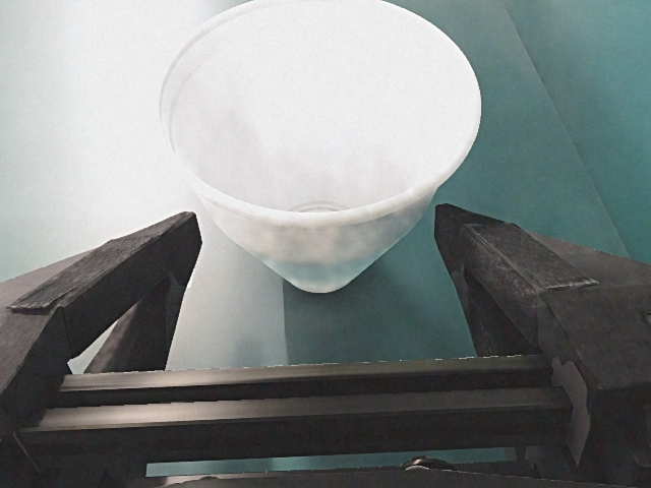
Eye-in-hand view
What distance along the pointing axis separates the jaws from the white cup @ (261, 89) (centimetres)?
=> 3.2 cm
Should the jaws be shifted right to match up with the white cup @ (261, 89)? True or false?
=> false
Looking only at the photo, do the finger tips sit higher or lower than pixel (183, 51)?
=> lower
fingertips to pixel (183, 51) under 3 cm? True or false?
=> false
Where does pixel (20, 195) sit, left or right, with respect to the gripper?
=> left
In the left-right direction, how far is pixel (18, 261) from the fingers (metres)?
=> left: 0.108 m
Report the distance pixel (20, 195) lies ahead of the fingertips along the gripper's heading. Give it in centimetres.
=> 5.5 cm
